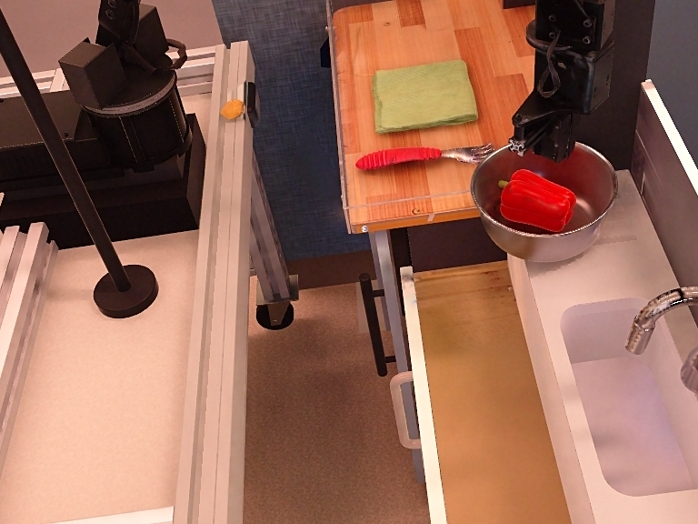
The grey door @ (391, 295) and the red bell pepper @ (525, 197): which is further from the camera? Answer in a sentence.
Comparing the grey door @ (391, 295) with the red bell pepper @ (525, 197), the object at greater depth is the grey door.
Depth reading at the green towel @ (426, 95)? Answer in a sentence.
The camera sees the green towel @ (426, 95) at a depth of 90.2 centimeters.
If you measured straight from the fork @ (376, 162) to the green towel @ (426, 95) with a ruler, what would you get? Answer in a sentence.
A string stretched from the fork @ (376, 162) to the green towel @ (426, 95) would measure 11.9 centimeters.
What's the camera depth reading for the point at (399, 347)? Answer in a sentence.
The distance between the lens and the point at (399, 347) is 94.2 centimeters.
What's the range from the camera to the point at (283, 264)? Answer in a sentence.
The depth at the point at (283, 264) is 132.0 centimeters.
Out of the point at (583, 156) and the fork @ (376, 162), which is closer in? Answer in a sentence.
Of the point at (583, 156) and the fork @ (376, 162), nearest the camera position is the point at (583, 156).
